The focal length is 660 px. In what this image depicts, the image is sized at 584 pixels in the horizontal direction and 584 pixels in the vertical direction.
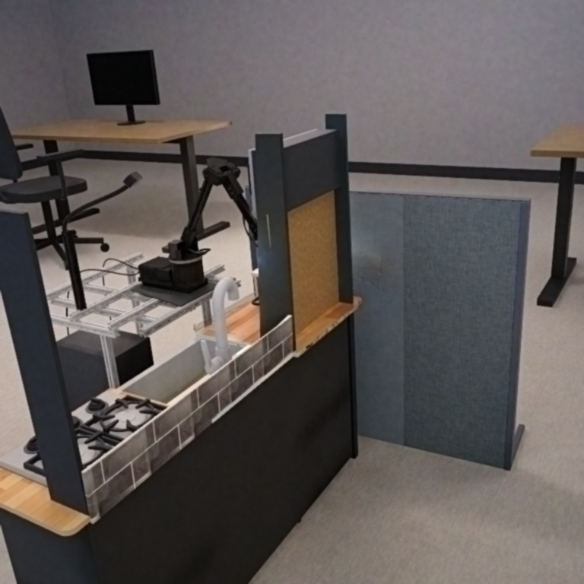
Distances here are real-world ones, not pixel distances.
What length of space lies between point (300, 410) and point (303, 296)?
29.9cm

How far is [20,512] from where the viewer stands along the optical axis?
1124 mm

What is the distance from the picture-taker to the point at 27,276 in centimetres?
95.8

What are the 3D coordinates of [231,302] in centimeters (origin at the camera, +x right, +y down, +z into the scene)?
(-30.8, 5.2, 337.2)

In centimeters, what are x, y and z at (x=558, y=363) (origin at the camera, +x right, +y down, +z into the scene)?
(103.3, 27.8, 256.4)

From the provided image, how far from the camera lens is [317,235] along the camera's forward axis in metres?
1.735

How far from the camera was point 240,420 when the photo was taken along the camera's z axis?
1485mm

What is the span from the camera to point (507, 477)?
1.952 meters

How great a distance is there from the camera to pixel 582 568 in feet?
5.295

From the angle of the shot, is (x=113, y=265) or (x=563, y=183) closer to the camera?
(x=113, y=265)

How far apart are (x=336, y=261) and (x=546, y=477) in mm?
889

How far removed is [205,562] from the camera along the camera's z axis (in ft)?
4.732

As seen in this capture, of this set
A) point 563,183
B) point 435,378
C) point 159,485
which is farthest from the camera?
point 563,183

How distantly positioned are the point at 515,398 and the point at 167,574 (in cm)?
108.9

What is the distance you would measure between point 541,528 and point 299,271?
0.934 meters

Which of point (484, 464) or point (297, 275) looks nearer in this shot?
point (297, 275)

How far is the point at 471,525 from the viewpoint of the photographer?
5.820 feet

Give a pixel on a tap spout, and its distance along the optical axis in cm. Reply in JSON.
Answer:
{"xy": [233, 290], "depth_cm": 151.6}
